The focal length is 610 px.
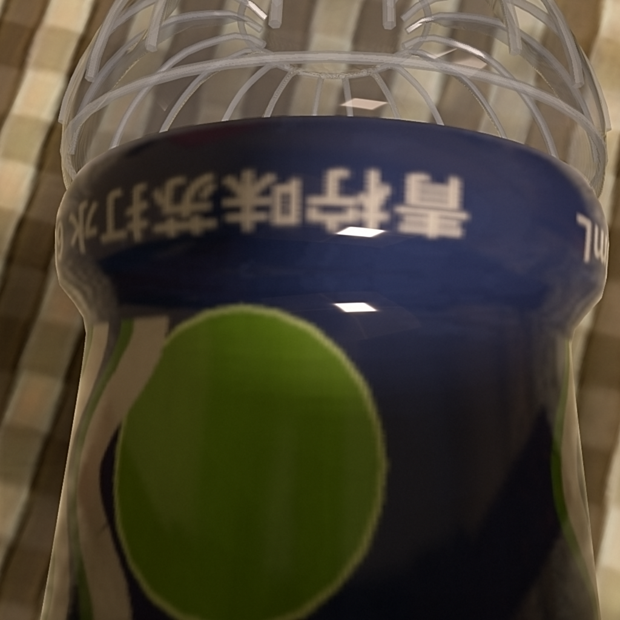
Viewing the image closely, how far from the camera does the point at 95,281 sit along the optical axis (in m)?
0.061

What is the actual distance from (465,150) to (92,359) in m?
0.043

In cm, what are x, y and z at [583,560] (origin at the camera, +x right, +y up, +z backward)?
(2.7, -2.5, -6.0)

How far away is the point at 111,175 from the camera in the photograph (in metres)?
0.057

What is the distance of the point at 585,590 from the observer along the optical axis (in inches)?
2.33

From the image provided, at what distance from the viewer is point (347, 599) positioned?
48 millimetres

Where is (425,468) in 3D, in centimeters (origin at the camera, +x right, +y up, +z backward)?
(1.0, -1.3, -5.1)

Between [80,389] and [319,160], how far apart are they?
0.126 feet

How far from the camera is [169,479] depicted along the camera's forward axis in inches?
2.08

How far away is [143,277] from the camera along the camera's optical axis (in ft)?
0.185

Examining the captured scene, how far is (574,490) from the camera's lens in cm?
6.1

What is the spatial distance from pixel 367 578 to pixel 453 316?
2.3 cm

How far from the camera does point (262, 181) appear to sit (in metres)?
0.050

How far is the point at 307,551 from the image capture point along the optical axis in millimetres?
49

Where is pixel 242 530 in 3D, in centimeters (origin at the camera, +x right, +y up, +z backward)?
(-0.5, -1.8, -5.0)

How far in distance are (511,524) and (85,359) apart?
0.047m

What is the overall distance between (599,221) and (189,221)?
0.137 feet
